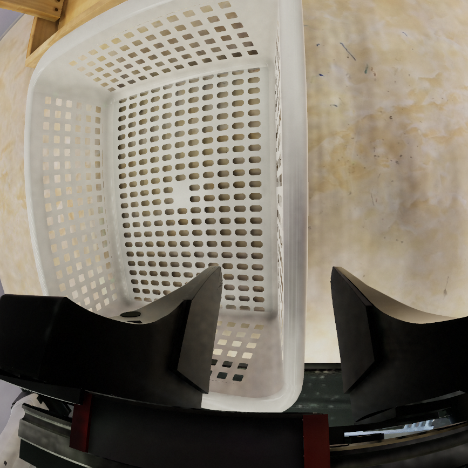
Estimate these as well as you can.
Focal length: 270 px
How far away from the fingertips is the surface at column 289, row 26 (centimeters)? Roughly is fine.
About 14 cm.

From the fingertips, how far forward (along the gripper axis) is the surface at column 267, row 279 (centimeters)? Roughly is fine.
About 6 cm.

